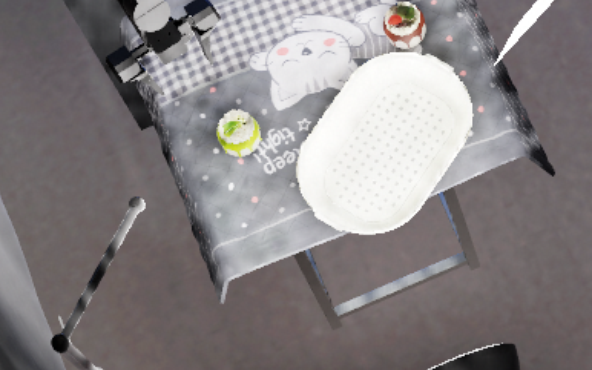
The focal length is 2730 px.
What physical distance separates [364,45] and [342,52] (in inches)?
1.46

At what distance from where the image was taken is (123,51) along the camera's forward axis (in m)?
4.246

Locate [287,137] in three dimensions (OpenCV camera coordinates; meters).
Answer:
(-0.014, -0.077, 4.404)

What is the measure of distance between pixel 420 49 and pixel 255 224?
1.292 feet

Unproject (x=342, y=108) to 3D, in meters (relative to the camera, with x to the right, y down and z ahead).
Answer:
(0.075, -0.123, 4.370)

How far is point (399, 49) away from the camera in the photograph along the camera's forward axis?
4.426 m

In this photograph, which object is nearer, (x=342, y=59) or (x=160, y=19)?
(x=160, y=19)

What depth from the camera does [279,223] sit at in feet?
14.289

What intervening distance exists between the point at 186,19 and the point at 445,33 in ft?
1.473

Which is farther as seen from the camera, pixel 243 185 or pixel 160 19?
pixel 243 185

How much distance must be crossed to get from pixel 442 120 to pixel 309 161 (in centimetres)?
22.4

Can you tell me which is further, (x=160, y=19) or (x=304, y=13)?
(x=304, y=13)

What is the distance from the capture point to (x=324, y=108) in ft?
14.477

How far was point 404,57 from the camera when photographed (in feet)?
14.329

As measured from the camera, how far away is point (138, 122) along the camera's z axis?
5.257 meters

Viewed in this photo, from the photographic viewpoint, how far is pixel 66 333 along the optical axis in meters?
3.793

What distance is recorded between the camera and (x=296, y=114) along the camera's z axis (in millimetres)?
4417

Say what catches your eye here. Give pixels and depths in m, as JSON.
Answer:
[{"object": "white oval basket", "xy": [345, 163], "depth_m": 4.364}]
